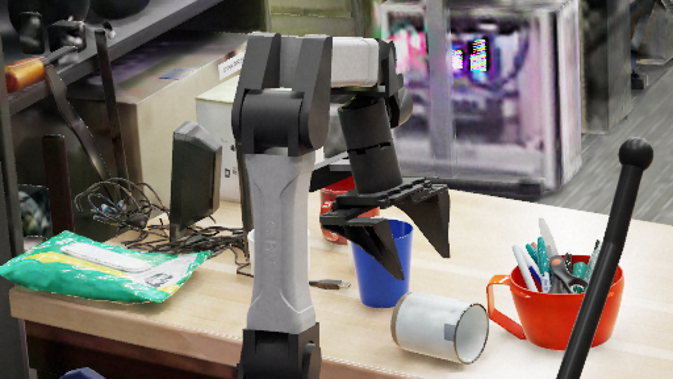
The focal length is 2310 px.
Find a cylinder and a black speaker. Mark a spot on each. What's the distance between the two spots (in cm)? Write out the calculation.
Cylinder: pixel (423, 325), depth ≈ 272.4 cm
Black speaker: pixel (204, 184), depth ≈ 312.0 cm
Difference across the image ≈ 32.7 cm
Depth difference = 312.0 - 272.4 = 39.6 cm
Straight-line distance = √(difference across the image² + depth difference²) = √(32.7² + 39.6²) = 51.4 cm
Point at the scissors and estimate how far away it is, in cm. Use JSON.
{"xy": [560, 275], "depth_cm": 277.4}
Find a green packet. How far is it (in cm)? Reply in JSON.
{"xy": [111, 265], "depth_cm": 301.2}
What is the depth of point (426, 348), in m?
2.733
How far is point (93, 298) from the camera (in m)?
2.976
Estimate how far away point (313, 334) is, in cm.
253.4
